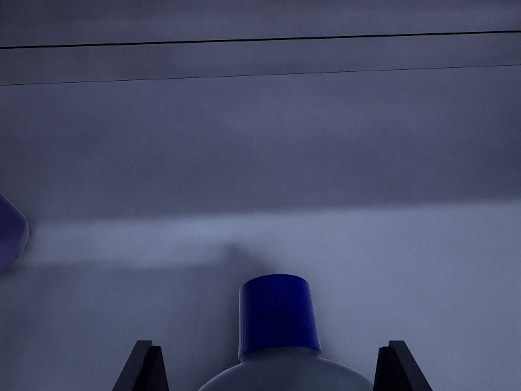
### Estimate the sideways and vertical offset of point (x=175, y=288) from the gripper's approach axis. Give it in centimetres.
left 5.6, then down 4.5

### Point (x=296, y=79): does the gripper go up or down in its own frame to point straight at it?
up

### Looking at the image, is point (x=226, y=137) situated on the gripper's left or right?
left

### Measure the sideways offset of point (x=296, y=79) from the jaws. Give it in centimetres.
right 3.6

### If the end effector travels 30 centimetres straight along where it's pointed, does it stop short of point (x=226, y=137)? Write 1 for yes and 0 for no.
0

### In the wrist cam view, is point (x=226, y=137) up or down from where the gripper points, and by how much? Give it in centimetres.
up 1.9

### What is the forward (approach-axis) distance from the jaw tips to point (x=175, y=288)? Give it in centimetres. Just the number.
8.7

